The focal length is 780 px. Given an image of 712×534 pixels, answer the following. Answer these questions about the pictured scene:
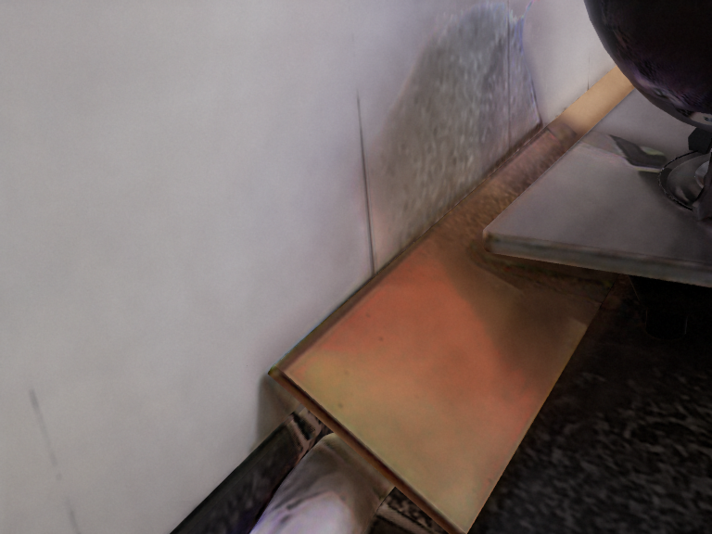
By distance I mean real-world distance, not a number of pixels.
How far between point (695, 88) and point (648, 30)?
4.5 centimetres

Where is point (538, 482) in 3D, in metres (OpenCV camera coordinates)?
(0.103, 0.122, 0.441)

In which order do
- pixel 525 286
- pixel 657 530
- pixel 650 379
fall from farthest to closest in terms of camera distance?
pixel 525 286, pixel 650 379, pixel 657 530

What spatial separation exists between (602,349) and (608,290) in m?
0.064

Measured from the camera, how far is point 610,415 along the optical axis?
0.489 meters

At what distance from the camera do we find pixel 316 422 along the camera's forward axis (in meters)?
0.460

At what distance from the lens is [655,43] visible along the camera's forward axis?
45.6 cm

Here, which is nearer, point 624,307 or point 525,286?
point 525,286

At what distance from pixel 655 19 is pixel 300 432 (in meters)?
0.310

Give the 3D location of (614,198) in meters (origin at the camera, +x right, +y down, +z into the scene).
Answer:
(0.185, -0.049, 0.559)

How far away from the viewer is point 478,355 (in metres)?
0.487

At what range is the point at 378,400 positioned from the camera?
1.398 ft

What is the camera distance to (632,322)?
0.586m

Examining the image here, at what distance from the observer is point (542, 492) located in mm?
433

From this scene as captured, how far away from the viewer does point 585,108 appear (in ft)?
2.699

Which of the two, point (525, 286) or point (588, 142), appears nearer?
point (525, 286)

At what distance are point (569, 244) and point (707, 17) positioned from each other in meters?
0.152
